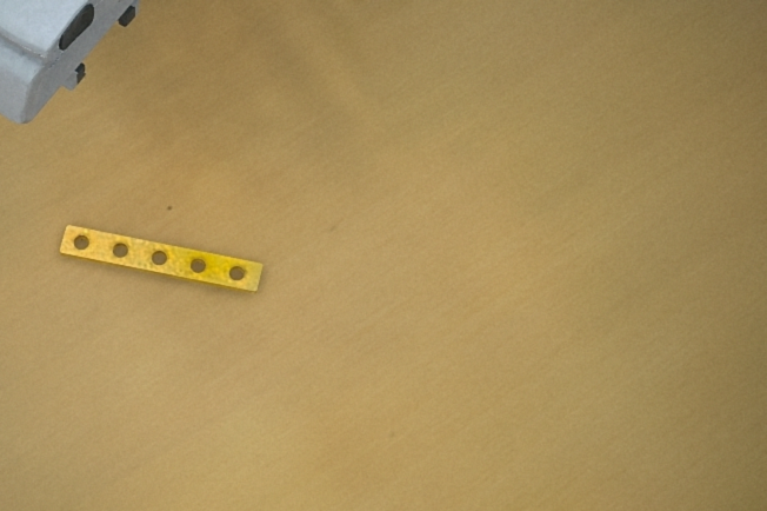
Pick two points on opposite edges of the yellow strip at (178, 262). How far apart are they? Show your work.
Physical size ≈ 15.2 cm
Endpoints: (62, 239), (259, 279)
Size in the image = √((259 - 62)² + (279 - 239)²) = 201 px
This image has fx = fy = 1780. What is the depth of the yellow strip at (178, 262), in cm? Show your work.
Distance from the camera = focal length × physical size / size in the image = 1780 × 15.2 / 201 = 134.6 cm
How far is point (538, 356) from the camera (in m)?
1.354
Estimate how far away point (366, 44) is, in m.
1.445
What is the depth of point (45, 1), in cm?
105.5
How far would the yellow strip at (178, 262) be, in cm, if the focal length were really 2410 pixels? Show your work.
Distance from the camera = focal length × physical size / size in the image = 2410 × 15.2 / 201 = 182.2 cm
